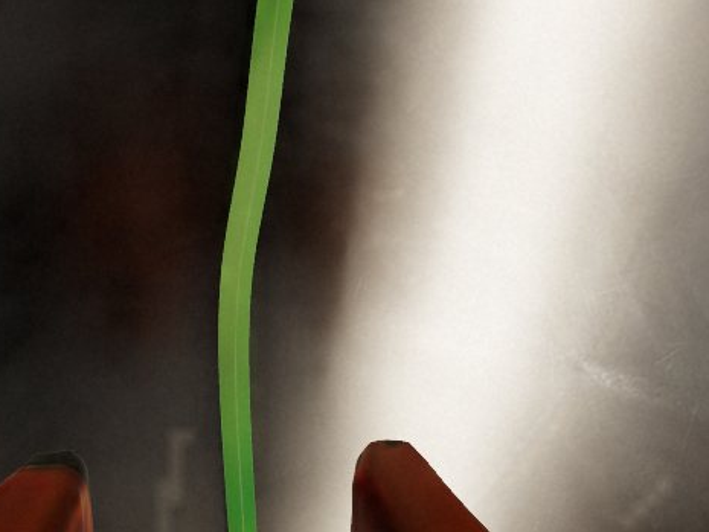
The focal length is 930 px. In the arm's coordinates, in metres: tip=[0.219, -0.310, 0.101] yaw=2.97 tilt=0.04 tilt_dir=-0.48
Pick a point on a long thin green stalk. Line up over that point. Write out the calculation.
Long thin green stalk: at (240, 278)
Going straight down, the gripper lands at: (227, 403)
Error right in the image ≈ 0.001 m
Error up in the image ≈ 0.022 m
Image right, in the arm's axes = (cos(yaw), sin(yaw)) = (cos(2.97), sin(2.97)) = (-0.985, 0.171)
Image up, in the arm's axes = (-sin(yaw), cos(yaw)) = (-0.171, -0.985)
Move = error right * image right + error up * image up = 0.001 * (-0.985, 0.171) + 0.022 * (-0.171, -0.985) = (-0.005, -0.021) m
New position = tip + move = (0.219, -0.310) + (-0.005, -0.021) = (0.214, -0.331) m
Length of the move = sqrt((-0.005)^2 + (-0.021)^2) = 0.022 m
Lined up before the move (within 0.02 m)? 0.022 >= 0.02, so no
